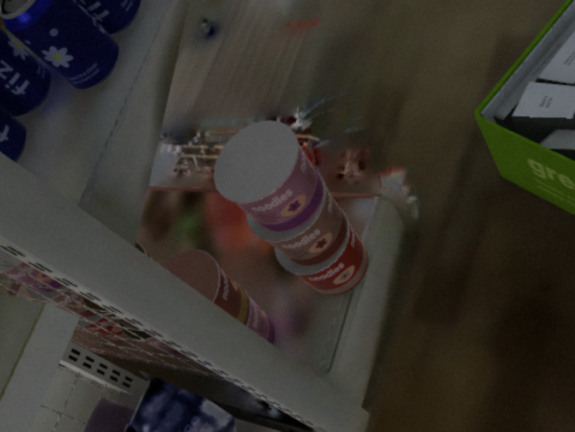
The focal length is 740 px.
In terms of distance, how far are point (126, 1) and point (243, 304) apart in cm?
47.4

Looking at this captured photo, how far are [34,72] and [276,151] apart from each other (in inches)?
12.00

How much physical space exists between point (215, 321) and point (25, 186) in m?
0.298

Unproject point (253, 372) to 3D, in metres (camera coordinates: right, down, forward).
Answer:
(-0.042, 0.190, 0.895)

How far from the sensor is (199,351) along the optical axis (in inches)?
31.67

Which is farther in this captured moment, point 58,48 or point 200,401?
point 200,401

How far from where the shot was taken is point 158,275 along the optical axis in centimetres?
74.0

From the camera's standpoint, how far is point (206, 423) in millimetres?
1012

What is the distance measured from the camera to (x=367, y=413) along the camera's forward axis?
1.169m

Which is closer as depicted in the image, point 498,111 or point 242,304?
point 242,304

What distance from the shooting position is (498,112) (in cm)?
115.5

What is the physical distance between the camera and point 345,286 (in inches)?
43.93

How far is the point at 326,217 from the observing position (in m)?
0.997

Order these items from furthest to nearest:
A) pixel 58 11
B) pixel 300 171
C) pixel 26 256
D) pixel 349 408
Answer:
pixel 349 408
pixel 300 171
pixel 58 11
pixel 26 256

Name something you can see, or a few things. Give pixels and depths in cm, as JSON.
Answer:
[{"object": "white shelf structure", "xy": [26, 214], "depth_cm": 60.1}, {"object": "green box", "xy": [533, 160], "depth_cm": 111.4}, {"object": "noodle cup", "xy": [347, 275], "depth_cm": 109.8}]

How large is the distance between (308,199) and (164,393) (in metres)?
0.350

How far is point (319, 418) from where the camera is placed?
1041mm

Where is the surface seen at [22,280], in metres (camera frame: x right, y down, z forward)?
(-0.399, 0.096, 1.095)
